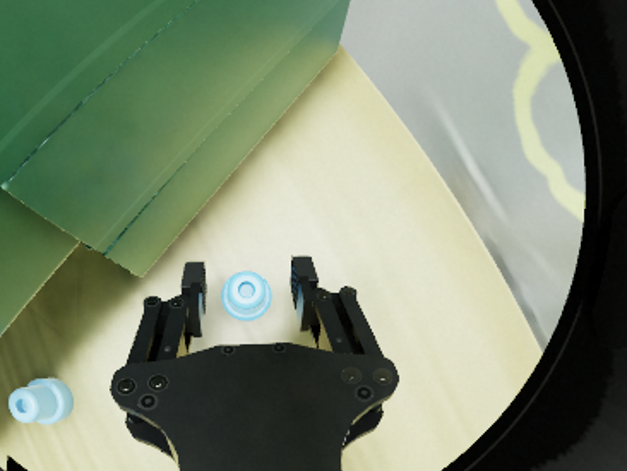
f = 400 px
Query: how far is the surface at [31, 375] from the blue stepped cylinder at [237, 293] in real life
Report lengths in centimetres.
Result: 13.9 cm
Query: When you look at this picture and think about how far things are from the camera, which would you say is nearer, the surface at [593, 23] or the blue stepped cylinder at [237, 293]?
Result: the surface at [593, 23]
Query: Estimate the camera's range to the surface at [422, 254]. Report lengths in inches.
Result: 9.5 in
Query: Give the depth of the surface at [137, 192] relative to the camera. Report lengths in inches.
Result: 5.5 in
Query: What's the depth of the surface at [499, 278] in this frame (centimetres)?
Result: 24.6 cm
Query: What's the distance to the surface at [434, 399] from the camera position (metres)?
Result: 0.219 m
